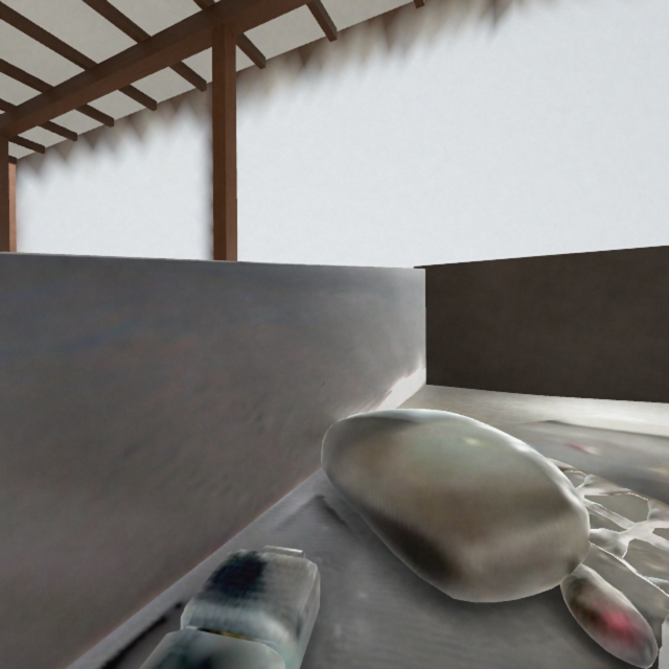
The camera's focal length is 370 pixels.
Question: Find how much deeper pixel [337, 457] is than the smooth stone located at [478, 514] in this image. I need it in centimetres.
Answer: 3.6

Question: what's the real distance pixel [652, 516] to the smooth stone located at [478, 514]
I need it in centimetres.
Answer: 3.9

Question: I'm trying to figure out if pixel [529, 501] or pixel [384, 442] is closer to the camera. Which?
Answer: pixel [529, 501]

